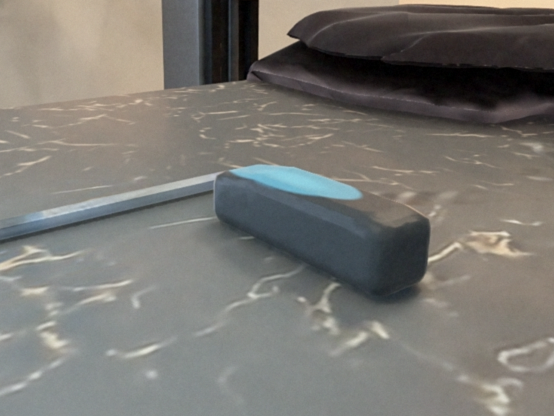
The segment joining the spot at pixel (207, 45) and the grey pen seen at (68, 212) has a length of 75.8 centimeters.
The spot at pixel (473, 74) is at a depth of 50.1 centimeters.
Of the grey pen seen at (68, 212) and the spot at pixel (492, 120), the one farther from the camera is the spot at pixel (492, 120).
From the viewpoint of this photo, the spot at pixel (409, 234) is 22.5 centimeters away.
